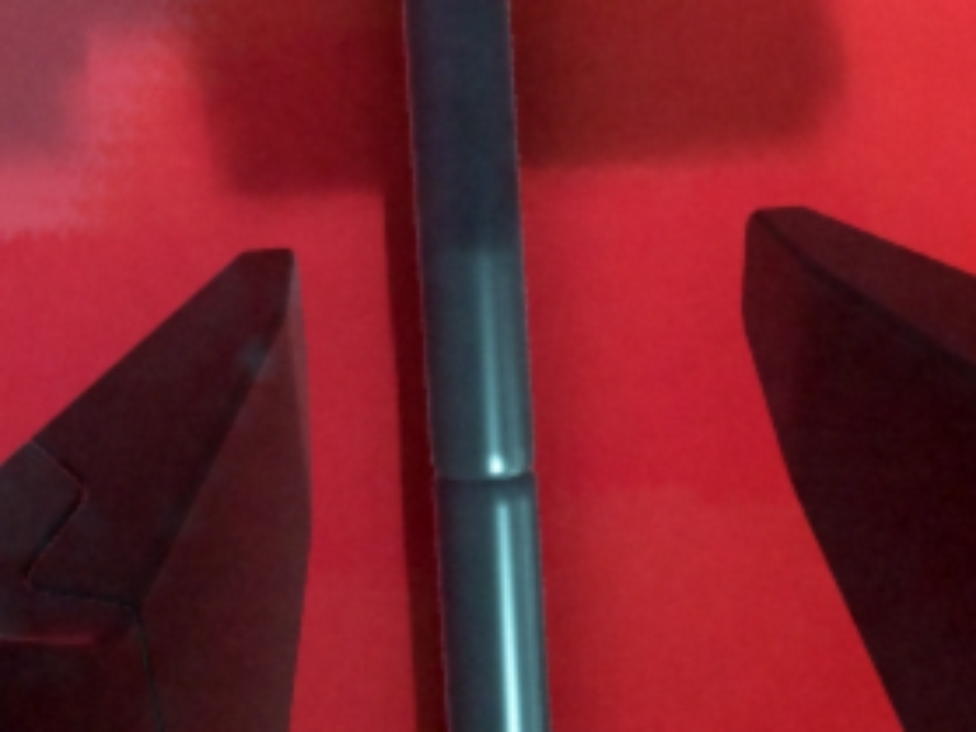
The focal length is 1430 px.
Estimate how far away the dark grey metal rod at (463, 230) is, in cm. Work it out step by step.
True span ≈ 1.1 cm
Endpoints: (416, 234), (520, 227)
Apparent span = √((520 − 416)² + (234 − 227)²) = 104 px
Distance = focal length × true span ÷ apparent span = 1430 × 1.1 ÷ 104 = 15.1 cm
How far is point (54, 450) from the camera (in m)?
0.074
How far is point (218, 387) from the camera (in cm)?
8.1
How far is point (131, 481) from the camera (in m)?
0.070
